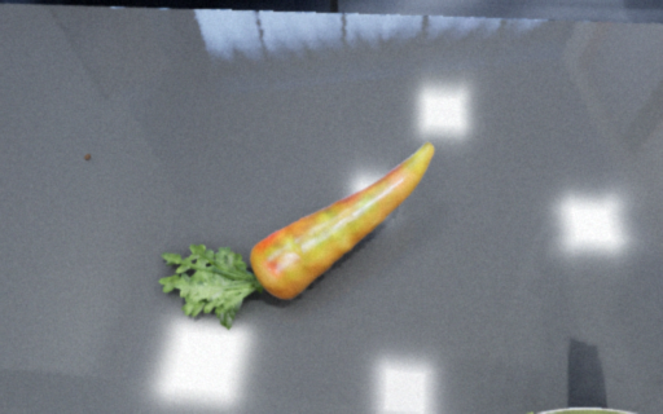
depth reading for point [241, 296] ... 29.8 centimetres
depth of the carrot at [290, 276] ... 28.5 centimetres
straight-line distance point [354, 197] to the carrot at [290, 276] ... 6.3 centimetres
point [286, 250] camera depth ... 28.6 centimetres
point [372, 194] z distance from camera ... 29.4 centimetres
